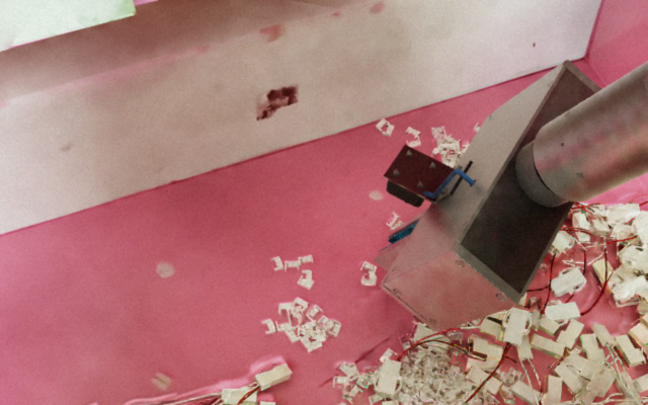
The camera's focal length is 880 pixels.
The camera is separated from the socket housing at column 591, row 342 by sixty-five centimetres.
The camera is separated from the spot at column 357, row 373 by sixty-four centimetres.
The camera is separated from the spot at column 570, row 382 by sixty-three centimetres.
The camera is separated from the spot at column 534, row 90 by fifty-one centimetres.
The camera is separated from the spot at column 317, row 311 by sixty-seven centimetres.
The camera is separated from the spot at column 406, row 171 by fifty-two centimetres.
